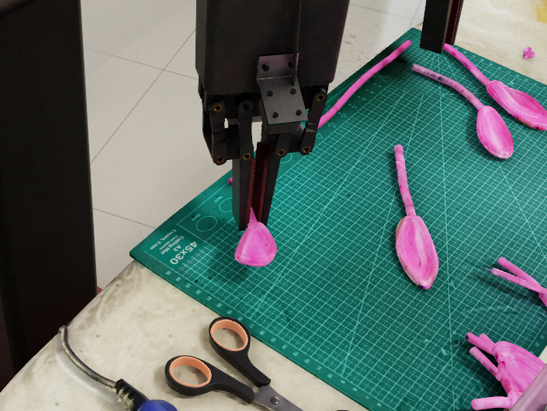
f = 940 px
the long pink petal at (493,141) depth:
86.3 centimeters
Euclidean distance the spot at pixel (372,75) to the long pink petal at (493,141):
14.3 centimeters
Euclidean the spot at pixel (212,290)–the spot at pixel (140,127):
134.8 centimeters
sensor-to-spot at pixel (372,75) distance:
93.3 centimeters
